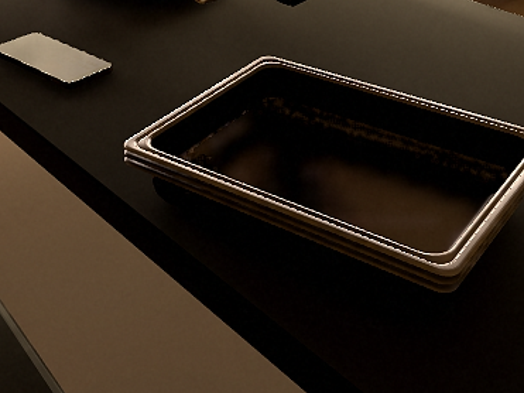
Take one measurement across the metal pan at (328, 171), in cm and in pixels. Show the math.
True size: about 32.1 cm
Edges: (172, 112), (508, 208)
Size in the image = sqrt((508 - 172)^2 + (208 - 112)^2) = 349 px
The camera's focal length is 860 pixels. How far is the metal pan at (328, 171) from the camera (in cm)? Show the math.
Depth = focal length * true size / size in the image = 860 * 32.1 / 349 = 79.1 cm
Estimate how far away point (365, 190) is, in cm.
82.8
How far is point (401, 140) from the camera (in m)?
0.89
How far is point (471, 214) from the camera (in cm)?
79.0
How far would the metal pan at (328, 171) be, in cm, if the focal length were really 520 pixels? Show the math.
Depth = focal length * true size / size in the image = 520 * 32.1 / 349 = 47.8 cm
